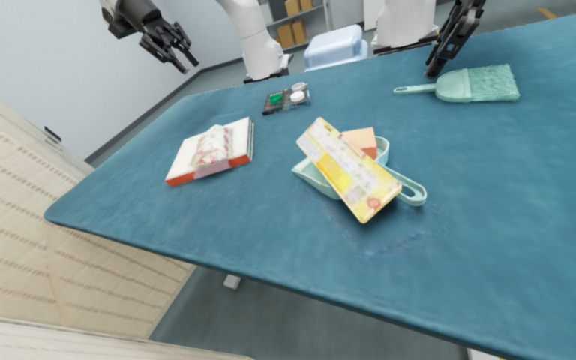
Could you tell me the width of the yellow box located at x=355, y=169, in cm? Number only.
6.4
i need the depth for the green hand broom located at x=466, y=79
Use cm. Number only.
39.5
At what distance from the camera does the black printed box located at x=266, y=108 appear, in cm? Number only.
57.9
Please report the distance between the lens and the yellow box located at x=355, y=169. Use cm. Number only.
26.8
